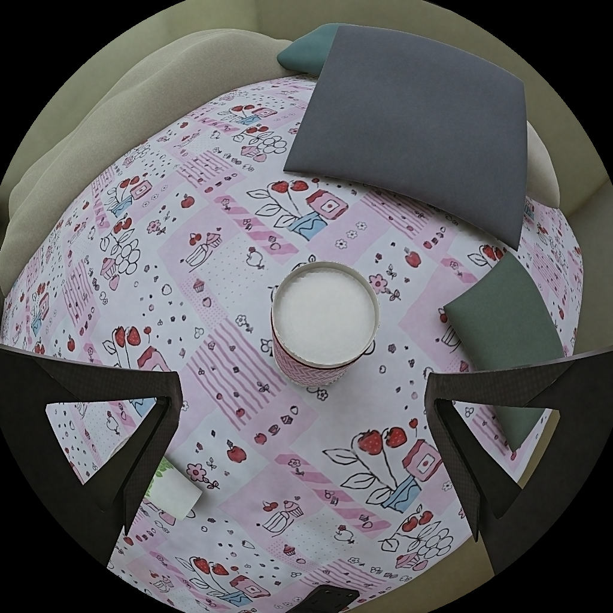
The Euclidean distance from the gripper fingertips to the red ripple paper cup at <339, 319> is 6 cm.
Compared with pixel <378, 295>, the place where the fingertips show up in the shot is lower.
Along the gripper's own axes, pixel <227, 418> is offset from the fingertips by 9 cm left, 11 cm down and 14 cm forward.
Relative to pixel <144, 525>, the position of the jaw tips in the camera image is higher.
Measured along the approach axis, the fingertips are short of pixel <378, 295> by 19 cm.
